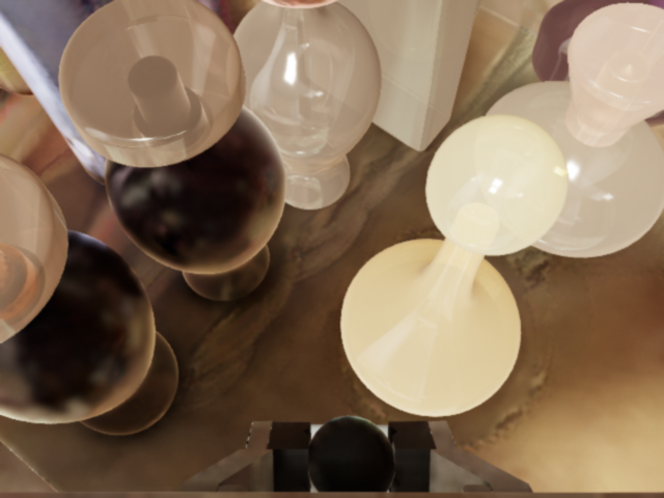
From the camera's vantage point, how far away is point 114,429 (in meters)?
0.257

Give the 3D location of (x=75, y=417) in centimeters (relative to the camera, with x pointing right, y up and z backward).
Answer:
(-7.9, -5.2, -20.0)

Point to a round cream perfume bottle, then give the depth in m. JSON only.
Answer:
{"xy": [460, 339], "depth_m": 0.241}

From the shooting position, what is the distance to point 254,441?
0.151m

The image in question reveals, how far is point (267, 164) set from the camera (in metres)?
0.214

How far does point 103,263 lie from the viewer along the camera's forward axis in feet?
0.654

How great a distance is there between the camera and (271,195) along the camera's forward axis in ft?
0.713

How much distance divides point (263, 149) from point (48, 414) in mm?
104

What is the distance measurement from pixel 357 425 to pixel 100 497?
60 mm

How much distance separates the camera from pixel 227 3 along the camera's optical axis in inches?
11.24

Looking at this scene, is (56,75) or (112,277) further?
(56,75)

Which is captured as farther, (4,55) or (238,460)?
(4,55)

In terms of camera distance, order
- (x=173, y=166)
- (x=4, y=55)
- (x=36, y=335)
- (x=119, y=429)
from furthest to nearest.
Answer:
(x=4, y=55)
(x=119, y=429)
(x=173, y=166)
(x=36, y=335)

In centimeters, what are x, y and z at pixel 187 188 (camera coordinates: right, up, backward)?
(-4.5, 1.9, -20.2)

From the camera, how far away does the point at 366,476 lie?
0.147 m

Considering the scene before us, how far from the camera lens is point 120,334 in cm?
19.4

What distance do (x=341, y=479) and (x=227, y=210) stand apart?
9.5 centimetres

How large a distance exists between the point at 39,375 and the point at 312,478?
0.087 metres
